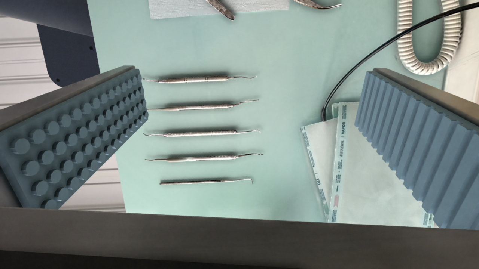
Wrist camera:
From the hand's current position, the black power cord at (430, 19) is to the right.
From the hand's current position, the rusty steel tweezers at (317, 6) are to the right.
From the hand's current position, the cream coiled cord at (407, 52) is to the right.
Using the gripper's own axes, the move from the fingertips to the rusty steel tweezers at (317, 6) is 8.1 cm to the right, 3.4 cm up and 26.4 cm forward.
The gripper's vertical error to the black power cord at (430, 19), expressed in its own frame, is 2.2 cm up.
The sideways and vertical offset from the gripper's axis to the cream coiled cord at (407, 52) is 20.5 cm to the right and 2.1 cm down.
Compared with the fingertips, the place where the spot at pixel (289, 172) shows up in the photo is lower.
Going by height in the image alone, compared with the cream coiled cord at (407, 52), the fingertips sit lower.
